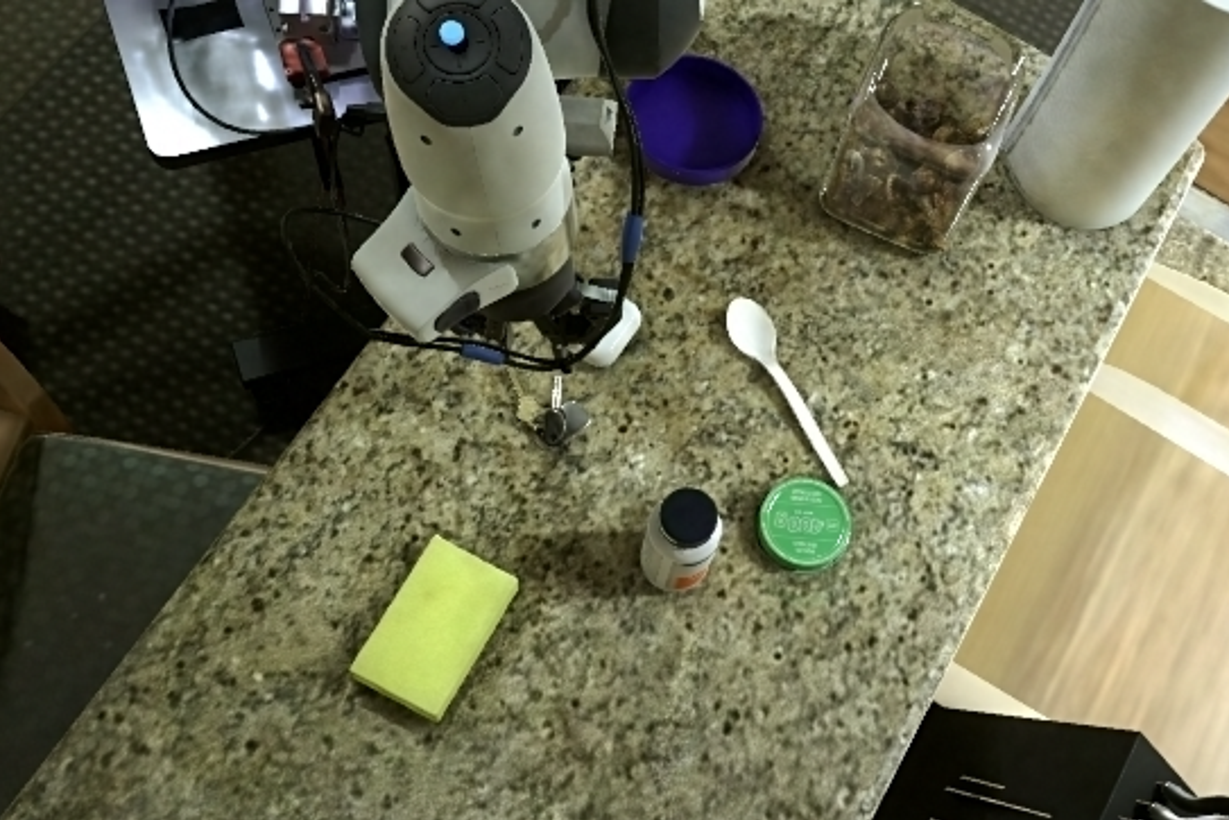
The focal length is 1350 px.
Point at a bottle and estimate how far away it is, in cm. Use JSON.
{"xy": [673, 560], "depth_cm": 92.1}
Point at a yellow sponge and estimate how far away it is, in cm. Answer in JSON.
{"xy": [417, 630], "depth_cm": 93.2}
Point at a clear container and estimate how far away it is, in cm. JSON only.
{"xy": [899, 141], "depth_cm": 100.2}
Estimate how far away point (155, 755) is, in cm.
89.8
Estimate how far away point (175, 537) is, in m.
1.270
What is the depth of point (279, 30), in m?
1.351
